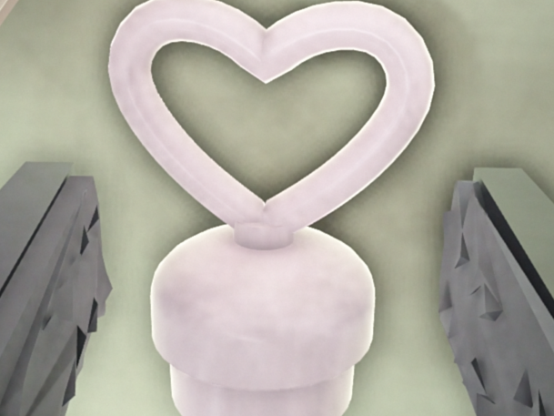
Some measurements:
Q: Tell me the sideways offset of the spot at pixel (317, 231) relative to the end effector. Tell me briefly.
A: Probably 0.4 cm to the right.
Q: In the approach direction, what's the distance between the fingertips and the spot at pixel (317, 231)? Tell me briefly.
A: Something like 0.5 cm.
